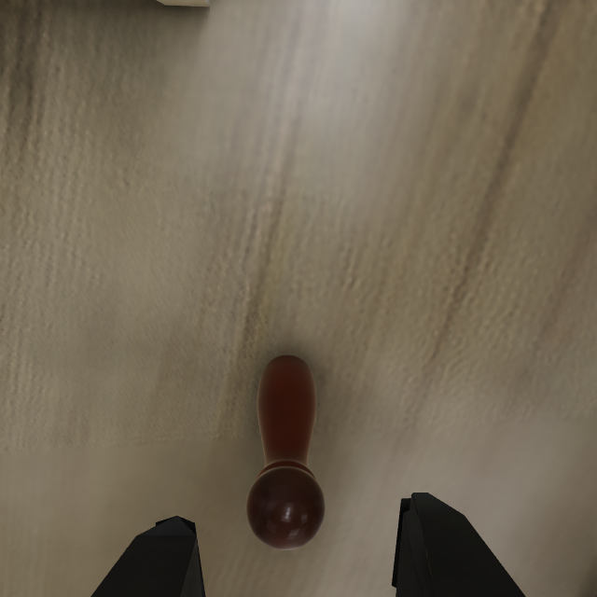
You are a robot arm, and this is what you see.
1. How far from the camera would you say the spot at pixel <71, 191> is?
150 mm
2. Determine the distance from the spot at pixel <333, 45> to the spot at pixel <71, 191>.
89 mm
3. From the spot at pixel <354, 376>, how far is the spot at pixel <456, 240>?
57 mm
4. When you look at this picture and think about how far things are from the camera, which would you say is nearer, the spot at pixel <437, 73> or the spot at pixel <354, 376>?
The spot at pixel <437, 73>
